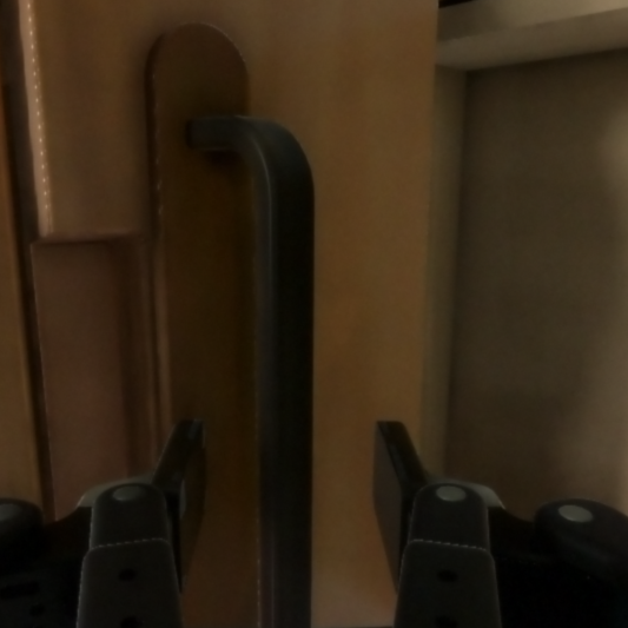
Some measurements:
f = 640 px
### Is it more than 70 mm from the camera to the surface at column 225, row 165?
Yes

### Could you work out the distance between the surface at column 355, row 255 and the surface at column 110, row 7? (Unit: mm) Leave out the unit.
105

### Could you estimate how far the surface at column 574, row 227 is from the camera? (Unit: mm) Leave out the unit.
308

